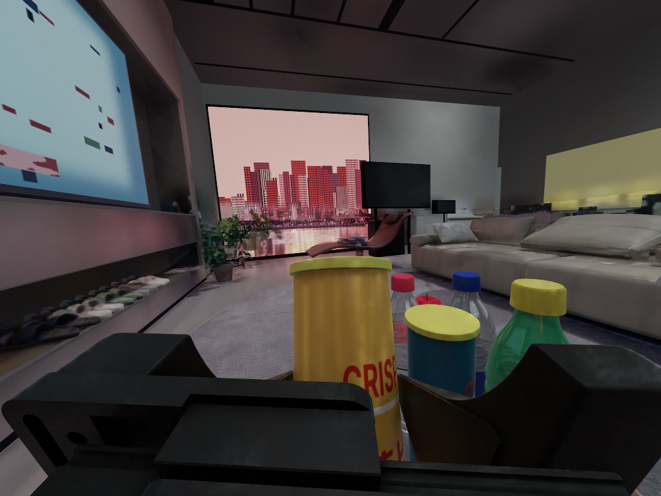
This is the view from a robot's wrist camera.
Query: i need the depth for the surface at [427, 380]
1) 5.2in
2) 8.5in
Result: 2
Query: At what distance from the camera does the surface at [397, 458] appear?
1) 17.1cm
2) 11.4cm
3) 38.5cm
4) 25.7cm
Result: 2
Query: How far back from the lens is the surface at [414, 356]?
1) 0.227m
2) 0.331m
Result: 1
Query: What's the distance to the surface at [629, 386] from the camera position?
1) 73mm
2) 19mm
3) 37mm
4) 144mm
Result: 3
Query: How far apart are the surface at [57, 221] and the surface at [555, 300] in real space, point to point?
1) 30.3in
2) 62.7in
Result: 2
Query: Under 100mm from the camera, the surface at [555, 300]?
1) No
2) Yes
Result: 1
